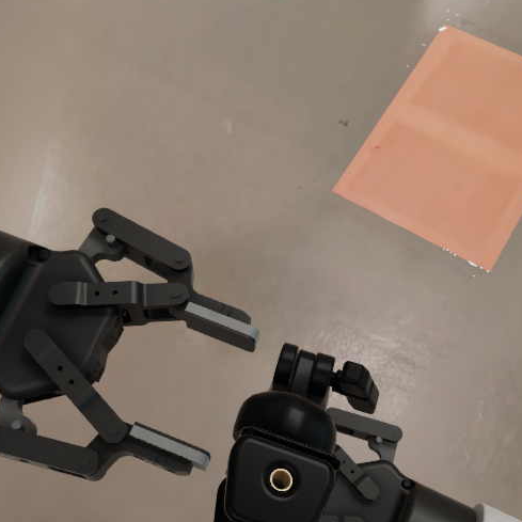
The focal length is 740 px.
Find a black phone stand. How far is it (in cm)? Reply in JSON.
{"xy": [261, 509], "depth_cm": 24.1}
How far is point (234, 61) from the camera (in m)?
1.49
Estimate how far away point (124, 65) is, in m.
1.50
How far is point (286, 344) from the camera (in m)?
0.30
